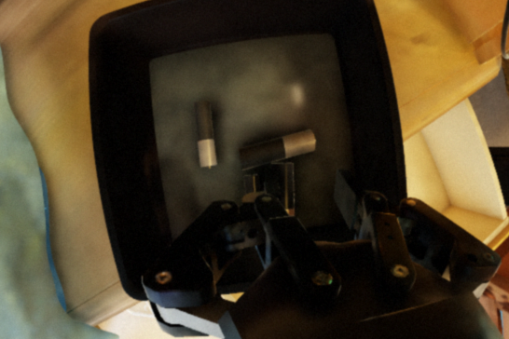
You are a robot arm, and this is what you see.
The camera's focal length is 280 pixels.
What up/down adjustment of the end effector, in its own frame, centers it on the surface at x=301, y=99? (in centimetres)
Up by 4.9 cm
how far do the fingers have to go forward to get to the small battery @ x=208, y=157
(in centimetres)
0.6 cm
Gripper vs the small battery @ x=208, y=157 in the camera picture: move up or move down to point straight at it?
Up
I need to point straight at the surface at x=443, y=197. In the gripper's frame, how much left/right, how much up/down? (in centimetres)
Right by 25.1 cm and down by 9.5 cm
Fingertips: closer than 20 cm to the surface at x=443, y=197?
No
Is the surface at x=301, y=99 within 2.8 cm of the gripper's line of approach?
No
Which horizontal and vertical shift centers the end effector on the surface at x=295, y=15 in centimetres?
Left by 0.6 cm and up by 10.6 cm
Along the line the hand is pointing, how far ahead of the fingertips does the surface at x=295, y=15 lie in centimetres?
3.1 cm
